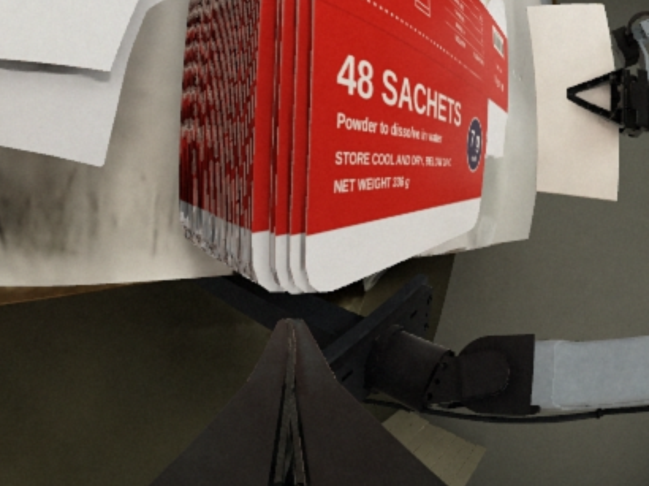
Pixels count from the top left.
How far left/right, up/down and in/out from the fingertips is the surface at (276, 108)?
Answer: left by 0.1 in; up by 2.2 in; forward by 2.0 in
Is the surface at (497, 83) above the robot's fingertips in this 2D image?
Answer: yes
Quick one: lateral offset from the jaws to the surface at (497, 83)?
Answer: right by 8.1 in
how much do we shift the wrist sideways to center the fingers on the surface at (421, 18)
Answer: right by 3.0 in
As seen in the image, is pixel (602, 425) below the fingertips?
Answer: yes
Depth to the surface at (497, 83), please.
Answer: about 10.8 in
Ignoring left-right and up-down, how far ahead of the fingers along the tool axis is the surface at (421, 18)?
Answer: about 4.8 in
